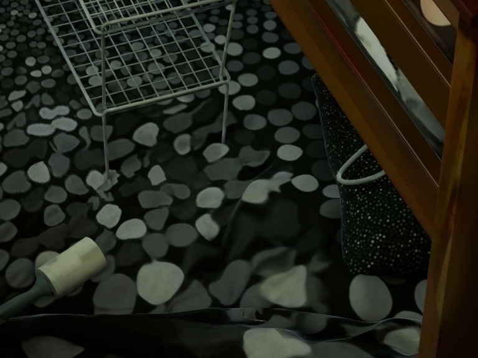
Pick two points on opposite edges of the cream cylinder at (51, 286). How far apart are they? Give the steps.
Physical size ≈ 6.0 cm
Endpoints: (39, 267), (59, 298)
Size in pixels = √((59 - 39)² + (298 - 267)²) = 37 px
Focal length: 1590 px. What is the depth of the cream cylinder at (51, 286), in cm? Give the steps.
Distance from the camera = focal length · physical size / size in pixels = 1590 · 6.0 / 37 = 257.8 cm
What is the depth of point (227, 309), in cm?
252.7
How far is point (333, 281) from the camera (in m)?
2.544
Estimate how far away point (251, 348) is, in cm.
240.4
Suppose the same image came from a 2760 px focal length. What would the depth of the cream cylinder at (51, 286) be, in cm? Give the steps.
Distance from the camera = focal length · physical size / size in pixels = 2760 · 6.0 / 37 = 447.6 cm
